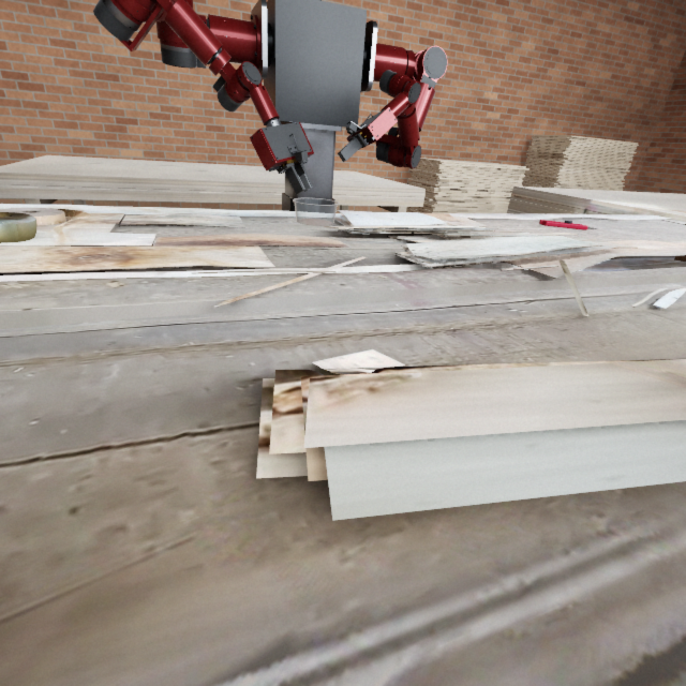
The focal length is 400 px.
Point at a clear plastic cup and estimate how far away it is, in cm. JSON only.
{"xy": [318, 214], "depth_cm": 106.7}
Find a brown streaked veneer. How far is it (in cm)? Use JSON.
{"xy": [232, 240], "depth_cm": 82.1}
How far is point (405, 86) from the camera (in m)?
1.136
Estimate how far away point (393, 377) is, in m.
0.317
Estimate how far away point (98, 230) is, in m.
0.809
